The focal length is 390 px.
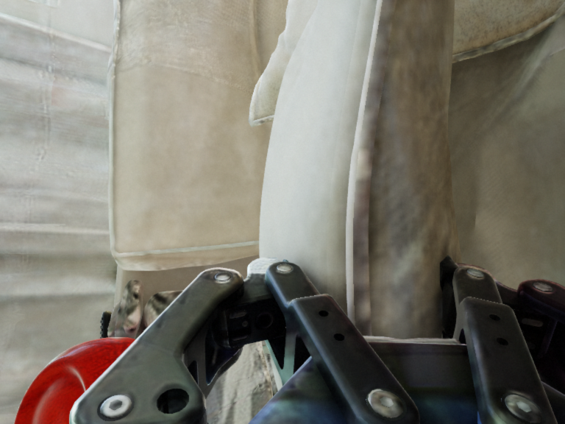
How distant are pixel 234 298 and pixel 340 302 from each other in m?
0.031

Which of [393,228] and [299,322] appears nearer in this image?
[299,322]

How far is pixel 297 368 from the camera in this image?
103 millimetres

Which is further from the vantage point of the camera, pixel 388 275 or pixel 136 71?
pixel 136 71

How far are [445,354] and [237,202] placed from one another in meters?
0.564

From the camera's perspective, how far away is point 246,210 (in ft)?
2.139

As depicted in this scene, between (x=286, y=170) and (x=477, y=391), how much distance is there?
9.2cm

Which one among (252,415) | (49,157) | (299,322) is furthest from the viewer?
(49,157)

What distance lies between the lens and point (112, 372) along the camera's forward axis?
8.2 centimetres

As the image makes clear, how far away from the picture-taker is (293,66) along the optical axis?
9.84 inches

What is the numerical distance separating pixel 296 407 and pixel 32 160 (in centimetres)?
90.3

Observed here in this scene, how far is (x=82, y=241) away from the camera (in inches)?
31.45

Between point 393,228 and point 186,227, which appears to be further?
point 186,227

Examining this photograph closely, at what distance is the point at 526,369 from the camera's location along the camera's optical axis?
0.080 meters

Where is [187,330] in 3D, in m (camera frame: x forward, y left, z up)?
(0.096, 0.023, -0.029)

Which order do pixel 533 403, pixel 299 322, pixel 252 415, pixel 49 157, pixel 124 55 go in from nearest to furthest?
pixel 533 403, pixel 299 322, pixel 252 415, pixel 124 55, pixel 49 157

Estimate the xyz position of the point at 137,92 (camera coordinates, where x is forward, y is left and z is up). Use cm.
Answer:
(61.0, 22.4, 18.5)

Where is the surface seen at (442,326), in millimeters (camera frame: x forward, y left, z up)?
(134, -54, -39)

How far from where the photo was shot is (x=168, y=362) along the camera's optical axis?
85mm

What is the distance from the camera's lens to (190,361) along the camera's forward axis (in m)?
0.095

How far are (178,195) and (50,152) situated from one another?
0.428 meters

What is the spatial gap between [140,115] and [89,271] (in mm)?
375

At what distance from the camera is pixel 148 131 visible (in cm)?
59.7
